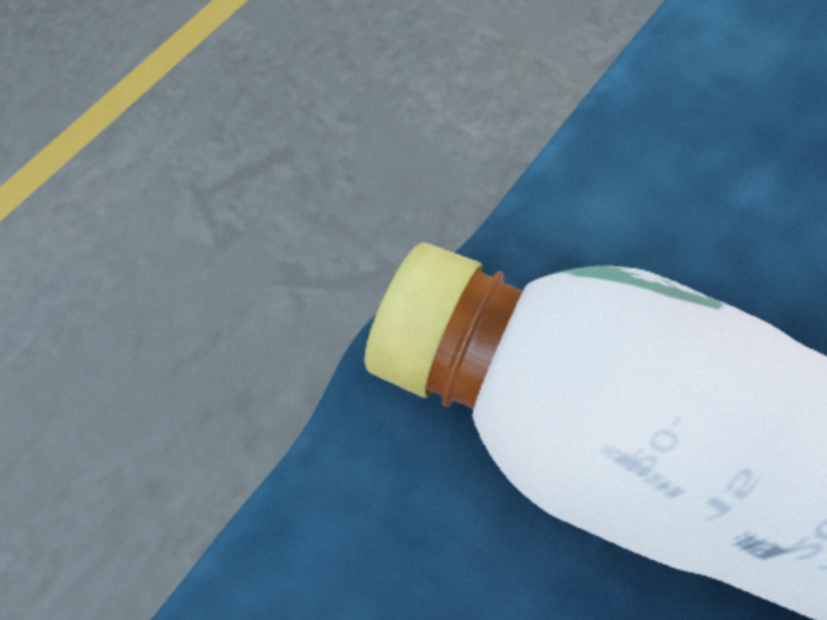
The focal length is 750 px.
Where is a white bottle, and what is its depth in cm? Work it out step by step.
Location: (592, 435)
Edges: (662, 562), (766, 323)
Size in pixels = sqrt((766 - 662)^2 + (562 - 323)^2) = 261 px
True size ≈ 6.0 cm
Depth = focal length * true size / size in pixels = 750 * 6.0 / 261 = 17.2 cm
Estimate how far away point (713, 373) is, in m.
0.16
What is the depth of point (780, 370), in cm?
16.5
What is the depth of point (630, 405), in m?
0.16
